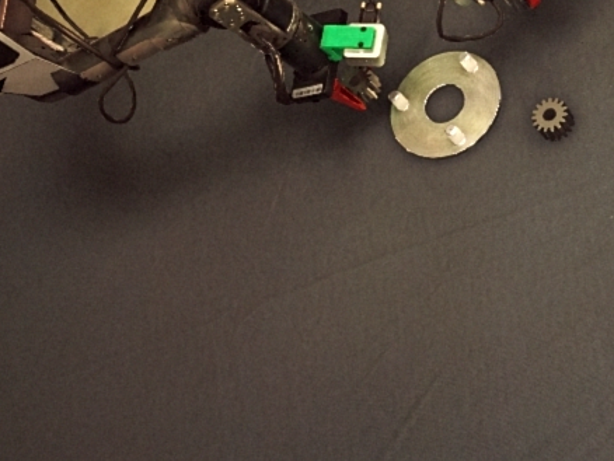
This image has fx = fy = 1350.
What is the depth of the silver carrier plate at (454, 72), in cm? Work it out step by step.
True size: about 13.7 cm
Edges: (405, 147), (489, 63)
Size in pixels = sqrt((489 - 405)^2 + (147 - 63)^2) = 119 px
Depth = focal length * true size / size in pixels = 1350 * 13.7 / 119 = 155.4 cm
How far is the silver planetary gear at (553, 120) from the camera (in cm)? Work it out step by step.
True size: about 4.5 cm
Edges: (541, 105), (567, 137)
Size in pixels = sqrt((567 - 541)^2 + (137 - 105)^2) = 41 px
Depth = focal length * true size / size in pixels = 1350 * 4.5 / 41 = 148.2 cm
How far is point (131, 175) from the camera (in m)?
1.70
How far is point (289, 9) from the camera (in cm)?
142.5
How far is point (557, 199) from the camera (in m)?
1.45
